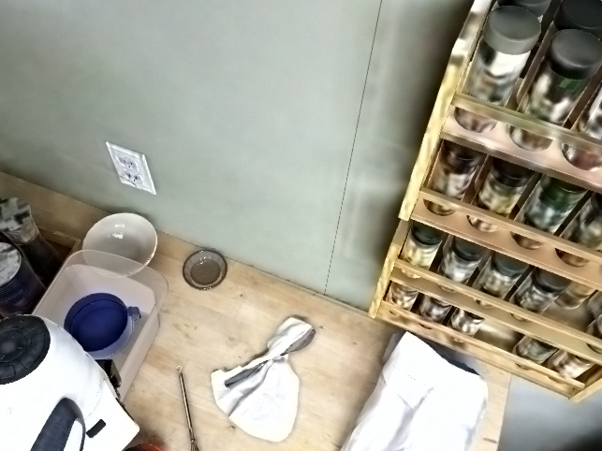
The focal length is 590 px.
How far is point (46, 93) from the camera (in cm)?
91.8
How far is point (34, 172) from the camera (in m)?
1.181
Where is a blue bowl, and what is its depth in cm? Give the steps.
Pixel: (90, 324)
Edges: (70, 307), (128, 339)
Size in the image = √((128 − 70)² + (339 − 307)²) = 66 px
True size ≈ 11.5 cm
Depth = focal length × true size ÷ size in the image = 590 × 11.5 ÷ 66 = 102.8 cm
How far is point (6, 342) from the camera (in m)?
0.523
